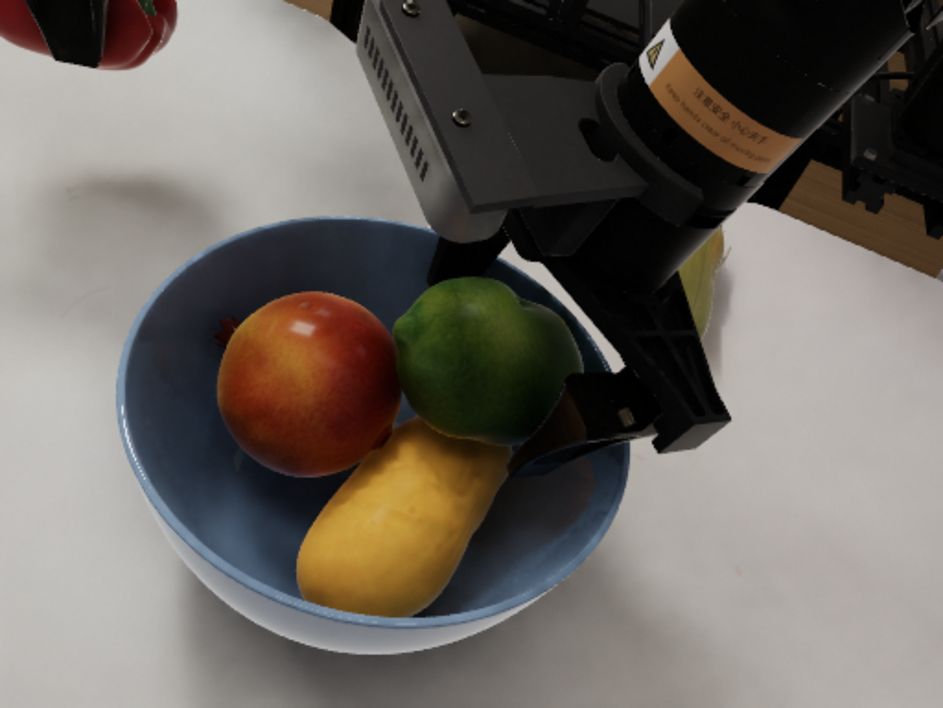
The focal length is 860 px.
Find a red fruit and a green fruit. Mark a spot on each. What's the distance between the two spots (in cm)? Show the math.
Red fruit: pixel (290, 399), depth ≈ 33.2 cm
Green fruit: pixel (476, 353), depth ≈ 33.2 cm
Gap in the image plane ≈ 7.4 cm
Depth gap = 33.2 - 33.2 = 0.0 cm
Total distance = √(gap in the image plane² + depth gap²) = √(7.4² + 0.0²) = 7.4 cm
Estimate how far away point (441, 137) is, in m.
0.24
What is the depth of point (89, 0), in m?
0.41
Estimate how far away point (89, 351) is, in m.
0.43
